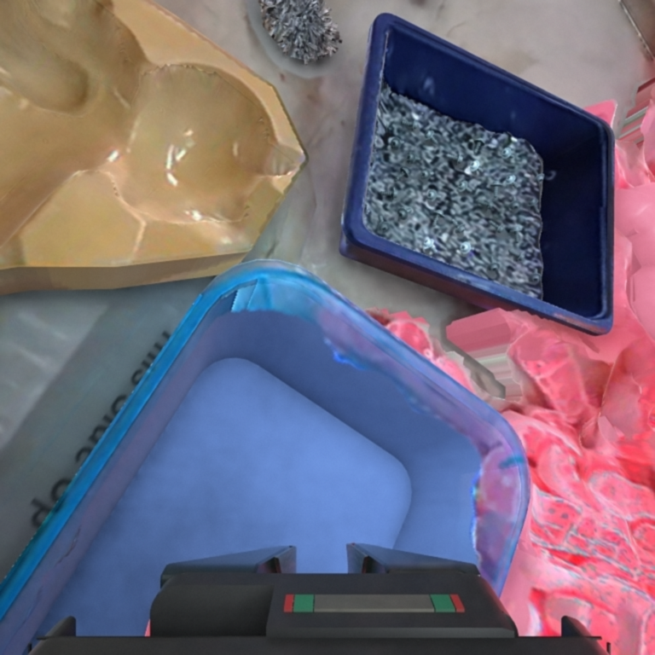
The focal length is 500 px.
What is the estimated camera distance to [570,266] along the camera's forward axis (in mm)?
330

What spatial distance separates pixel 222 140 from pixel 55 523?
19.0cm

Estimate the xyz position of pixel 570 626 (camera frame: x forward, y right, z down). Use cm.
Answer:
(9.1, 4.4, 5.4)

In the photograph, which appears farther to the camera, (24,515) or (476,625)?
(24,515)

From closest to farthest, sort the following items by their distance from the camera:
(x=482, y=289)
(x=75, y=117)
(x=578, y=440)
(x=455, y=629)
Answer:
1. (x=455, y=629)
2. (x=75, y=117)
3. (x=482, y=289)
4. (x=578, y=440)

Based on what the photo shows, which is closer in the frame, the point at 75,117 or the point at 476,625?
the point at 476,625

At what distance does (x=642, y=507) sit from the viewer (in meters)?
0.296

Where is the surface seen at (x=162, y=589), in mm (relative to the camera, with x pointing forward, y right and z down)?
(102, -33, 53)

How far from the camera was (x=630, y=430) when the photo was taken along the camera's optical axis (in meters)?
0.342

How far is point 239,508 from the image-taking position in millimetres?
244

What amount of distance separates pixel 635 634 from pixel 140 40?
1.146ft

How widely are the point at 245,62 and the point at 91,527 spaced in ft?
0.844

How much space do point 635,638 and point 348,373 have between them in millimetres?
172

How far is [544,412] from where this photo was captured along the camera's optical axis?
1.049 ft

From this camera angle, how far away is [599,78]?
445 mm

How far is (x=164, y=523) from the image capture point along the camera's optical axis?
0.750 feet

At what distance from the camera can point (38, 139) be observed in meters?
0.224

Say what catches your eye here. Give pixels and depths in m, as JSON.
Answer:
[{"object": "dark blue screw box", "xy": [571, 167], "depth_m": 0.353}]
